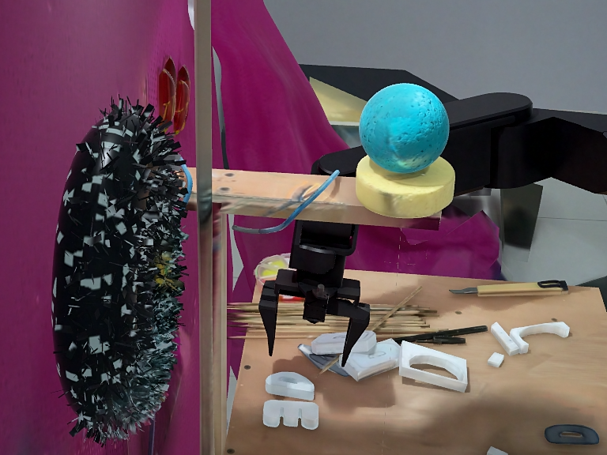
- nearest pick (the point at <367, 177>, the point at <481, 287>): the point at <367, 177>
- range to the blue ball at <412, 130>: 3.3 ft
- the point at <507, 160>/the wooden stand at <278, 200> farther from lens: the point at <507, 160>
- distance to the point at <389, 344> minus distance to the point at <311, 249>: 0.7 ft
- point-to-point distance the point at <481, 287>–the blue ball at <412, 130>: 2.0 ft
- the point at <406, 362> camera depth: 4.5 ft
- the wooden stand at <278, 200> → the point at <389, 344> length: 1.4 ft
